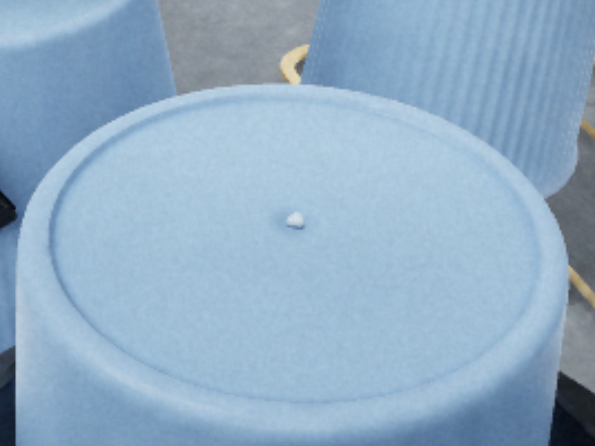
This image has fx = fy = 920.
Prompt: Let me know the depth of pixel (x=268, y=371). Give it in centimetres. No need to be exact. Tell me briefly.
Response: The range from the camera to pixel (x=268, y=371) is 8 cm.

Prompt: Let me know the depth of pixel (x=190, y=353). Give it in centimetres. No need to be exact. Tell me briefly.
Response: The range from the camera to pixel (x=190, y=353) is 8 cm.

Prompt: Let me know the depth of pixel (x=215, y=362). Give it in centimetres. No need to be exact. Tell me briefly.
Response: The range from the camera to pixel (x=215, y=362) is 8 cm.

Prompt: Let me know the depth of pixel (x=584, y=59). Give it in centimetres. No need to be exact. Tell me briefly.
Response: The range from the camera to pixel (x=584, y=59) is 23 cm.

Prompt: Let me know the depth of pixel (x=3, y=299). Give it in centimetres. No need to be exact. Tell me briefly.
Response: The range from the camera to pixel (x=3, y=299) is 17 cm.

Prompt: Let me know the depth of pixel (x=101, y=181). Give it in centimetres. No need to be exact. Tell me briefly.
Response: The range from the camera to pixel (x=101, y=181) is 10 cm.

